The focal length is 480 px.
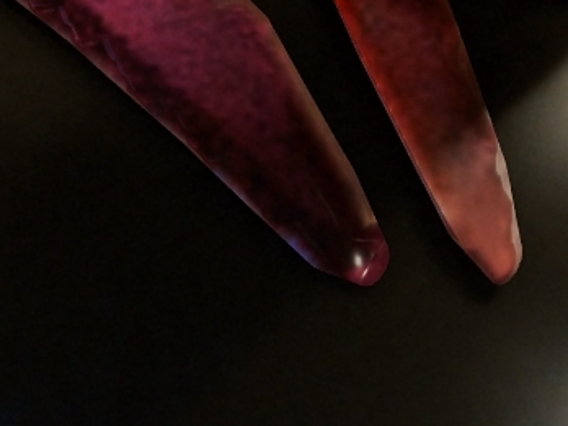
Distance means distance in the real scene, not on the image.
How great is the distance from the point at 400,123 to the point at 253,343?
0.142ft

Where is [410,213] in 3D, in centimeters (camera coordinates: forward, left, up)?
(8.0, -2.2, 0.0)

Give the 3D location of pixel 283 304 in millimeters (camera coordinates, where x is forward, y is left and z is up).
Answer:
(77, -1, -15)

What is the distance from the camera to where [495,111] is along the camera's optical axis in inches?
3.32

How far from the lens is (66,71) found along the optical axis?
0.099m

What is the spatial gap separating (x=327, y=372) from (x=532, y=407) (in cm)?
3.2

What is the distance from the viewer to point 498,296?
0.073 m

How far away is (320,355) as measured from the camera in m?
0.074

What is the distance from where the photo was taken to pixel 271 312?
0.254ft

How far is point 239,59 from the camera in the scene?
0.297ft

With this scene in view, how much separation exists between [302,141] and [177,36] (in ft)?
0.098

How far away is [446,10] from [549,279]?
0.052 m

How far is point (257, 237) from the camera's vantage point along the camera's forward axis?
8.2 centimetres

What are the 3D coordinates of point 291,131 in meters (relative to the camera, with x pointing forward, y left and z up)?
(0.085, -0.002, 0.013)

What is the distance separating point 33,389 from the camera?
78 millimetres

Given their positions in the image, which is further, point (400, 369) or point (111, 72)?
point (111, 72)

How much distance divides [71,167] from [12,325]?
28 millimetres

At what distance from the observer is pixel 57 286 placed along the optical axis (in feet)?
0.275

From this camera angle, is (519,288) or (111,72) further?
(111,72)

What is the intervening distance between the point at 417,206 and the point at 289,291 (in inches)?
1.02
